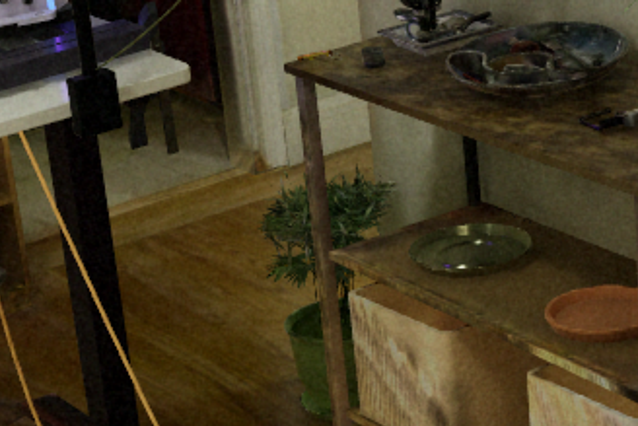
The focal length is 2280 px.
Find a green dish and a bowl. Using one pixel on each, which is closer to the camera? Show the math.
Green dish: pixel (434, 249), depth ≈ 385.1 cm
Bowl: pixel (539, 84), depth ≈ 340.3 cm
Comparison: 340.3 < 385.1
Answer: bowl
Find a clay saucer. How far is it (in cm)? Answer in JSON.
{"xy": [602, 318], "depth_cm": 349.2}
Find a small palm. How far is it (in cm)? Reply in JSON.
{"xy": [298, 214], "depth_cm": 409.7}
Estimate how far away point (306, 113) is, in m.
3.814
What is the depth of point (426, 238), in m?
3.874
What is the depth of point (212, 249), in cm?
518.9
